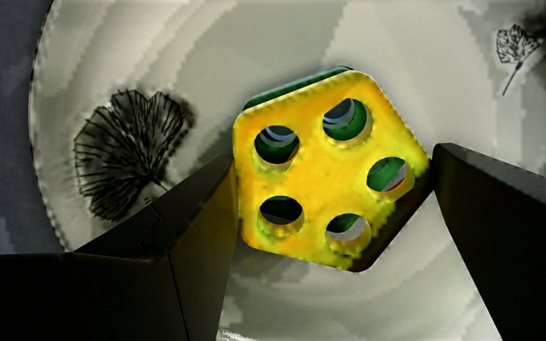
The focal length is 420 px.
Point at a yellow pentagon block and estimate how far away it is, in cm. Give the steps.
Location: (345, 189)
Edges: (238, 215), (421, 145)
Size in pixels = √((421 − 238)² + (215 − 145)²) = 196 px
Real size ≈ 4.9 cm
Depth = focal length × real size ÷ size in pixels = 420 × 4.9 ÷ 196 = 10.5 cm
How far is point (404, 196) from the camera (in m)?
0.11
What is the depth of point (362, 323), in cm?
16.0
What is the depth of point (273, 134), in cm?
14.2
